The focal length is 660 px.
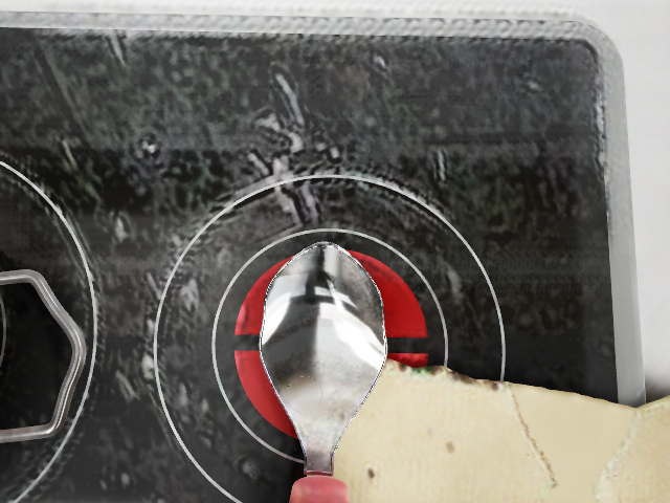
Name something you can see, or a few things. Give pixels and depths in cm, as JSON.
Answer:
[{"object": "red handled utensil", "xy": [343, 332], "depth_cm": 16.7}]

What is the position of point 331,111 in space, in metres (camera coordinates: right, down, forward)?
(-0.001, -0.038, 0.182)

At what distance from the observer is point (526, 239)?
0.178m

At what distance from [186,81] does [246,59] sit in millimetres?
18

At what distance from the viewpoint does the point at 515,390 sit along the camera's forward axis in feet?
0.552

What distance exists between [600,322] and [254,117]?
107 millimetres

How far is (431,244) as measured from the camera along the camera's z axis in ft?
0.581

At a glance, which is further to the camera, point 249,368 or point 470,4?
point 470,4

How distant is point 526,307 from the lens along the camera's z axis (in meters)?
0.175

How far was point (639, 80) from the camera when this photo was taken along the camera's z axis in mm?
190

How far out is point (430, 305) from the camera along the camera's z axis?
17.5 cm

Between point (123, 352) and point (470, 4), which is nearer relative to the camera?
point (123, 352)

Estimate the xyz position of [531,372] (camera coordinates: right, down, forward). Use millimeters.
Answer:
(51, 31, 172)

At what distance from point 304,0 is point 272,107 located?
0.035 m

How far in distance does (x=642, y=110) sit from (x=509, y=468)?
0.106 m

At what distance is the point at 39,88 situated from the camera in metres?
0.182

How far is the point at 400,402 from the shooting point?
0.167 m
